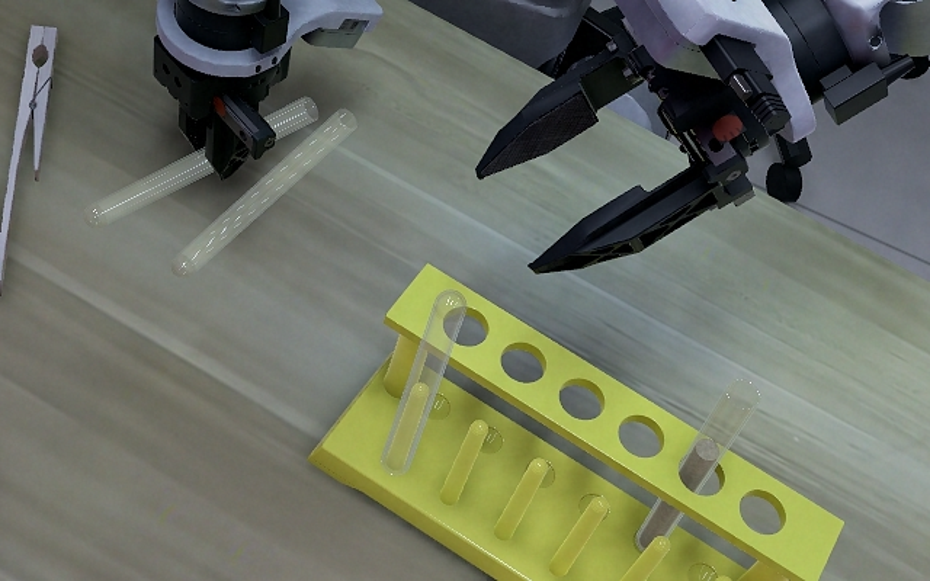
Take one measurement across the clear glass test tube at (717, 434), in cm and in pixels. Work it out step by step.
Actual size ~ 1.5 cm
Endpoints: (703, 424), (732, 444)
Size in the image = sqrt((732 - 703)**2 + (444 - 424)**2) = 35 px
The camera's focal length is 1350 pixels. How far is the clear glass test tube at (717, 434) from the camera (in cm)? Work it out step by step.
Depth = focal length * actual size / size in the image = 1350 * 1.5 / 35 = 57.9 cm
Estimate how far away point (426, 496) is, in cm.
66.3
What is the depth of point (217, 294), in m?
0.722
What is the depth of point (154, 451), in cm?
66.4
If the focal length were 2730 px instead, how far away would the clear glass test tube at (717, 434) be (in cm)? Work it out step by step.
Depth = focal length * actual size / size in the image = 2730 * 1.5 / 35 = 117.0 cm
